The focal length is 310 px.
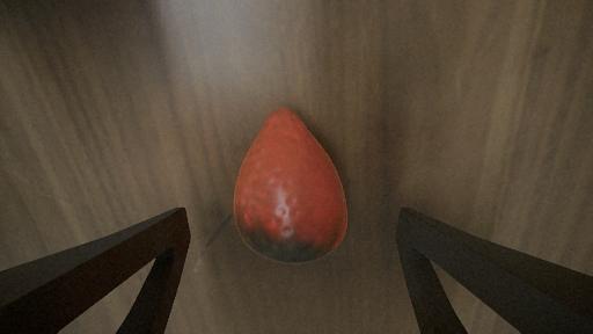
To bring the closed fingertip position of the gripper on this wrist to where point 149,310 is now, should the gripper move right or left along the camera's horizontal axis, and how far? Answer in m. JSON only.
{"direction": "left", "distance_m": 0.041}

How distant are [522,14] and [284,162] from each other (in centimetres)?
9.1

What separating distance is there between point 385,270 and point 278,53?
0.109 metres

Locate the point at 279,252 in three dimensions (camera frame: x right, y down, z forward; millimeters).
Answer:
(-5, 25, 91)

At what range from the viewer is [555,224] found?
5.35 inches

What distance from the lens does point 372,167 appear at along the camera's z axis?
123mm

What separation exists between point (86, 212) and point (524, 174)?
18.3cm

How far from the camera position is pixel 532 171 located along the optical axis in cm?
12.4

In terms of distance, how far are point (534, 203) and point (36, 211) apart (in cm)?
21.2

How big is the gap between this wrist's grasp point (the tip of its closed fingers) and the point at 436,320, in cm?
5.3

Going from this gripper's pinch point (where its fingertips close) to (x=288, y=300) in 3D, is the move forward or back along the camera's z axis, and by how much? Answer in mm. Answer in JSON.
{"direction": "forward", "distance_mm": 43}

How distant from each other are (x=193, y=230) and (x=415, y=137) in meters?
0.100

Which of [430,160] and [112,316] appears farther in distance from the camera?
[112,316]

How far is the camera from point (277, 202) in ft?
0.290

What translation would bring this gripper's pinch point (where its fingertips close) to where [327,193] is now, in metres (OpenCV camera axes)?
(0.010, -0.012, -0.020)

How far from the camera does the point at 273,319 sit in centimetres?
16.1

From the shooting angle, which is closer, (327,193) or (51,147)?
(327,193)

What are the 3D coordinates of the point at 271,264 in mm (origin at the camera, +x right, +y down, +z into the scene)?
(-12, 46, 145)

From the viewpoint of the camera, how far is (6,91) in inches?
4.28

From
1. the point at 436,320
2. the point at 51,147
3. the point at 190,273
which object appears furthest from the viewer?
the point at 190,273

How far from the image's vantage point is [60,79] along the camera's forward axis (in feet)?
0.351

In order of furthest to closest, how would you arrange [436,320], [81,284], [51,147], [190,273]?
[190,273] → [51,147] → [436,320] → [81,284]

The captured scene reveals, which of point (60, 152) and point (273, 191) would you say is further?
point (60, 152)

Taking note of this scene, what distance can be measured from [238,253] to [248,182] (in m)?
0.061

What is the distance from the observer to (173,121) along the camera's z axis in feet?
0.374

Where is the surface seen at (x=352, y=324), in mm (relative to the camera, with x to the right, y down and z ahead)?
(30, 83, 163)

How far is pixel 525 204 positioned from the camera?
0.131 metres
